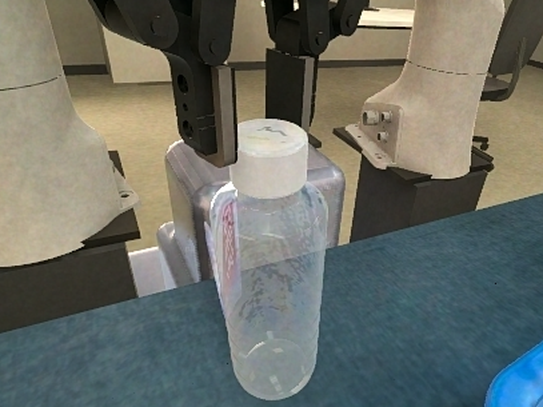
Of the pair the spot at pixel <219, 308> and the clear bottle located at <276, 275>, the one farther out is the spot at pixel <219, 308>.
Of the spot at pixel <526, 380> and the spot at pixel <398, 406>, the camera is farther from the spot at pixel <398, 406>.
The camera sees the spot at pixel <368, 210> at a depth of 640 mm.
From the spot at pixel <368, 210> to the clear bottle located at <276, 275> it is 494 mm.
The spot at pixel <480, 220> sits 440 mm from the camera.
